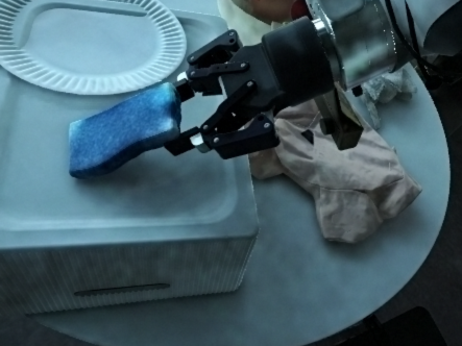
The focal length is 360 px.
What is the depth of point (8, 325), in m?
1.010
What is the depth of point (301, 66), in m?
0.319
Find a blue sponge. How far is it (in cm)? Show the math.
Position in the image: (94, 149)
Opposite edges: (69, 157), (181, 108)
Apparent size = √((181 − 69)² + (157 − 108)²) = 122 px
Physical size ≈ 11.4 cm
Depth = focal length × physical size ÷ apparent size = 360 × 11.4 ÷ 122 = 33.6 cm
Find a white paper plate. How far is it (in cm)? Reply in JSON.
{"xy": [107, 68], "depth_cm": 43.5}
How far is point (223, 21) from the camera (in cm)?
54.1
